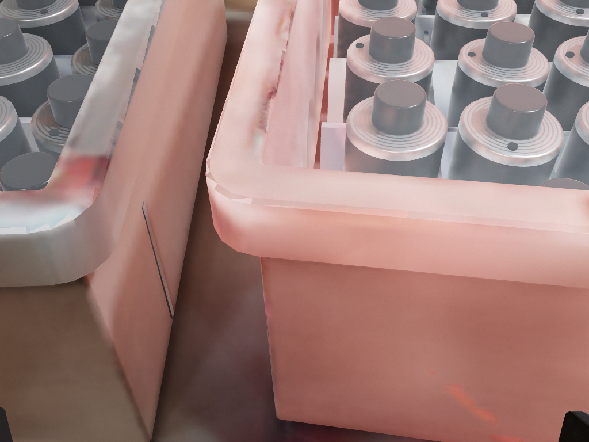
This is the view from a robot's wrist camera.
In this image, how far are the gripper's fingertips from the spot at pixel (581, 200)?
approx. 3 inches

Estimate depth: the spot at pixel (54, 379).
approx. 7 inches

need to line the fingers up with the spot at pixel (446, 191), which way, left or right?
right

The spot at pixel (54, 379) is to the right of the end effector, true?
no

